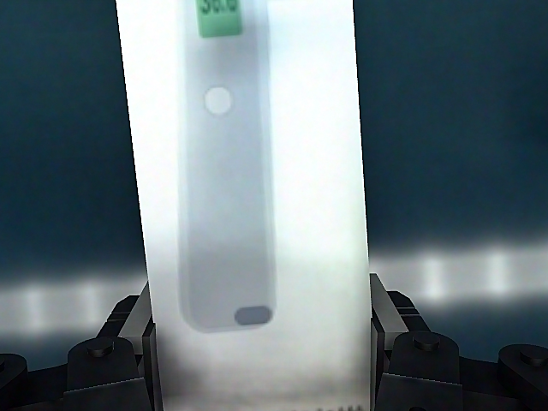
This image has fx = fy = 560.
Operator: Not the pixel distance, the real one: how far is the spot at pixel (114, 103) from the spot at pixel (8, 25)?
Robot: Close to 39 mm.
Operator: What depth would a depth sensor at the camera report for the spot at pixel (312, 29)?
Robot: Looks like 114 mm.
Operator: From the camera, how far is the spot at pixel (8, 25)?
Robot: The spot at pixel (8, 25) sits about 173 mm away.
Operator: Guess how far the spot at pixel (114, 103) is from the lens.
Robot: It's about 176 mm away.
